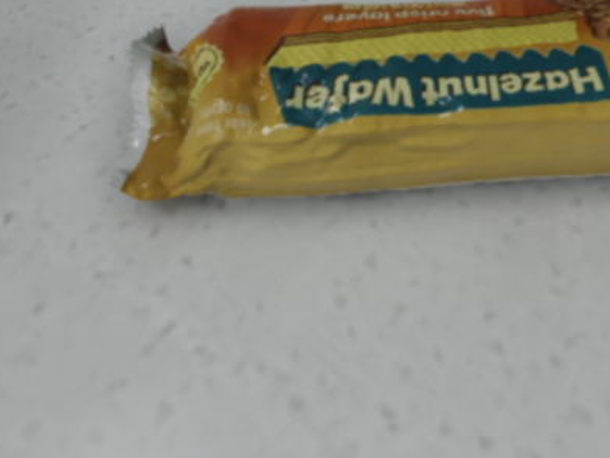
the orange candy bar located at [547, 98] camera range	9.6 cm.
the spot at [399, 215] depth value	11.2 cm.
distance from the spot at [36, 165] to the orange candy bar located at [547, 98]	10.9 cm.
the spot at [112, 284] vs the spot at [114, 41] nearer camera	The spot at [112, 284].
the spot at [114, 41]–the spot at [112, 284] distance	7.8 cm.
